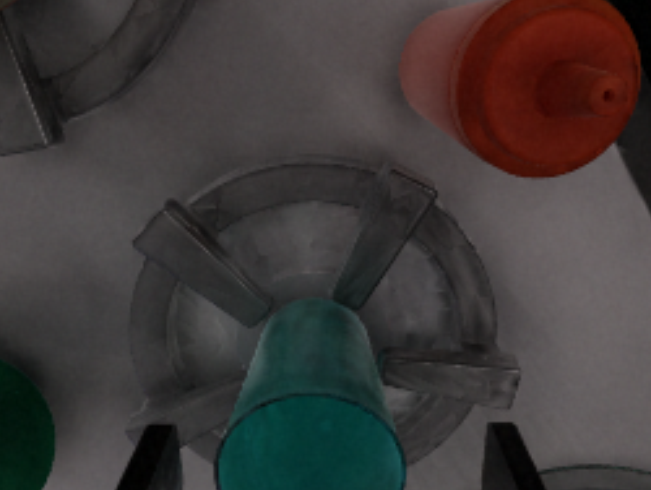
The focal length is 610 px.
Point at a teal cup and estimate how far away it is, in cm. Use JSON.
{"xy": [334, 436], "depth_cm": 20.0}
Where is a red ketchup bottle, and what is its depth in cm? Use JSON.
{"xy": [430, 71], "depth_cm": 14.0}
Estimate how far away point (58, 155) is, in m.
0.205
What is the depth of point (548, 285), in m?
0.224
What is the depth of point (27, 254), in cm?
21.7
